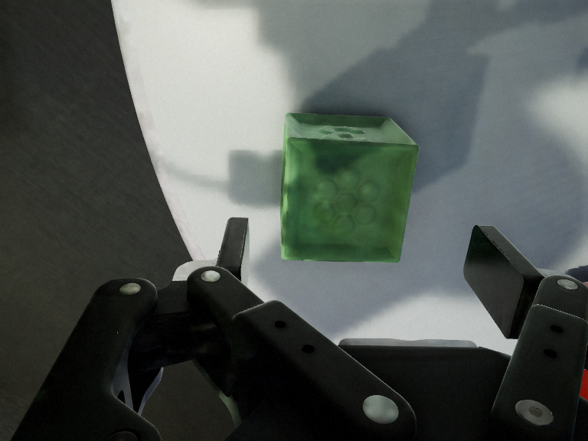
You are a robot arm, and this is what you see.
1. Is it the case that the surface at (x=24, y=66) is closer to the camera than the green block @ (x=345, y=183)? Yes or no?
no
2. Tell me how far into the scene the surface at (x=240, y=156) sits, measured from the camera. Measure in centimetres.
24.1cm
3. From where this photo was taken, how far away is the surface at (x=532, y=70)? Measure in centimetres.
22.8cm
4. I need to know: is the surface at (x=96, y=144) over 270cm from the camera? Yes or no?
no
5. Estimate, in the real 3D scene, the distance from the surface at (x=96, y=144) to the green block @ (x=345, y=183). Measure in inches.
50.0in
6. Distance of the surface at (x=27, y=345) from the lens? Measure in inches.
62.6in
